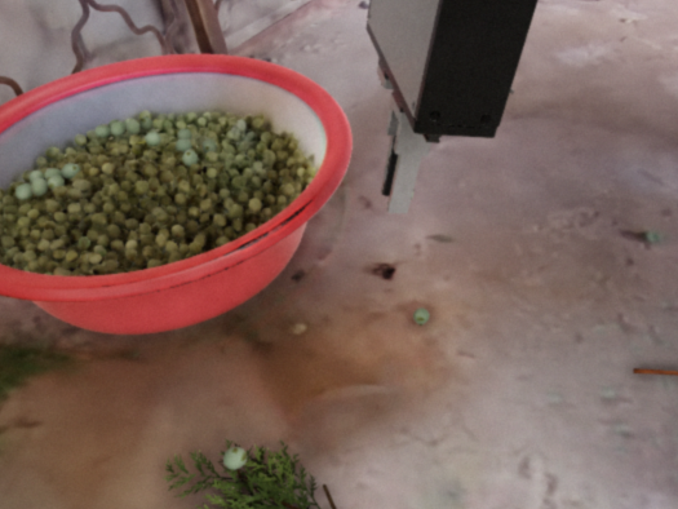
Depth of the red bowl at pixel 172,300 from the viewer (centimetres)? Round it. 50
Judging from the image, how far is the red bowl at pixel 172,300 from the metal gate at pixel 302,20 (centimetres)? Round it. 68
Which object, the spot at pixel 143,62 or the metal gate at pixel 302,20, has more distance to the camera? metal gate at pixel 302,20
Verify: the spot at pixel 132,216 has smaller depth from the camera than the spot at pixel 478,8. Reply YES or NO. NO
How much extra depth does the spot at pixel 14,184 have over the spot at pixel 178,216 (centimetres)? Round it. 8
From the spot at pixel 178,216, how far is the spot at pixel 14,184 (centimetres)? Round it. 20
